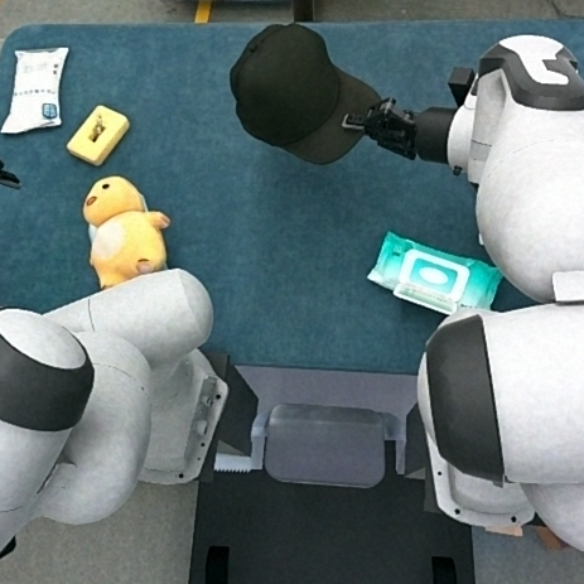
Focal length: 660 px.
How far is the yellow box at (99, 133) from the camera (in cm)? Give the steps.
Real span ≈ 11.3 cm
Opposite edges: (81, 157), (116, 112)
Span in pixels = √((116 - 81)² + (157 - 112)²) = 57 px
Depth = focal length × real span / span in pixels = 660 × 11.3 / 57 = 130.8 cm
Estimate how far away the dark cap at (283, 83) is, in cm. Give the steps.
Real span ≈ 22.5 cm
Opposite edges: (246, 46), (349, 150)
Span in pixels = √((349 - 246)² + (150 - 46)²) = 146 px
Depth = focal length × real span / span in pixels = 660 × 22.5 / 146 = 101.7 cm
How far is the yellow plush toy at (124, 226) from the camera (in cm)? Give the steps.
Real span ≈ 11.9 cm
Opposite edges: (94, 237), (163, 214)
Span in pixels = √((163 - 94)² + (237 - 214)²) = 73 px
Depth = focal length × real span / span in pixels = 660 × 11.9 / 73 = 107.6 cm
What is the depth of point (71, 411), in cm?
43.7
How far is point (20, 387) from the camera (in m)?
0.41
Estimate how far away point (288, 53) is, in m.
0.95
